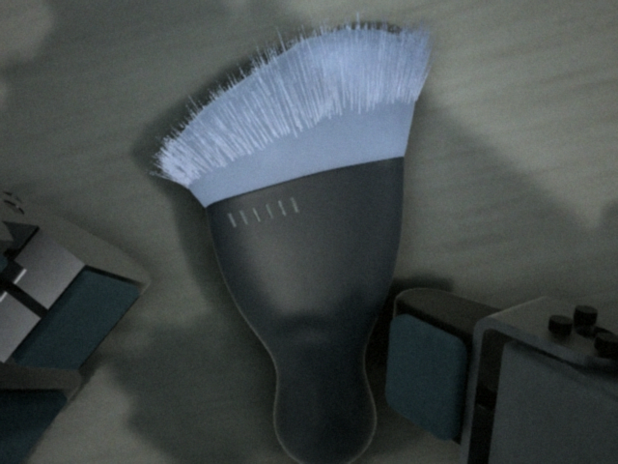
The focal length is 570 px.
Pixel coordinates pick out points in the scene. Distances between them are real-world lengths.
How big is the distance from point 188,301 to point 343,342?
41 millimetres

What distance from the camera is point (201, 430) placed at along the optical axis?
0.493 feet

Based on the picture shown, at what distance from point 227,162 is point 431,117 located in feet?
0.148

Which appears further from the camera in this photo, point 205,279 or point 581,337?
point 205,279

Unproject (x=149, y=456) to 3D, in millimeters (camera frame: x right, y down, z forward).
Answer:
(-43, 61, 154)

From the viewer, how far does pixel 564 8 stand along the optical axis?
11.4 cm

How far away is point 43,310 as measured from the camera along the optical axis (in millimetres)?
111

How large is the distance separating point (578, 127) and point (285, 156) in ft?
0.206

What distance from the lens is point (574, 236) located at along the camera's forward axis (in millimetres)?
127

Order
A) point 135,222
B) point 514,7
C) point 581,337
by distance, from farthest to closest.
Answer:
point 135,222 → point 514,7 → point 581,337

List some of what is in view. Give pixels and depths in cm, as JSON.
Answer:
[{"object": "brush", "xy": [314, 262], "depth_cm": 11.8}]

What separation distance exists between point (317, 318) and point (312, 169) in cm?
3.1

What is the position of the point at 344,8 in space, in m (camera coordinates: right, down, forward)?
(0.007, -0.046, 0.118)

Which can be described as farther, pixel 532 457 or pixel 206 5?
pixel 206 5

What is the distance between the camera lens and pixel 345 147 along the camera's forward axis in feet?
0.365

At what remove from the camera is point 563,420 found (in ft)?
0.300

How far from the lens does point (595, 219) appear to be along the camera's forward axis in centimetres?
12.6

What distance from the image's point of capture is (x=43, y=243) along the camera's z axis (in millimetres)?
106
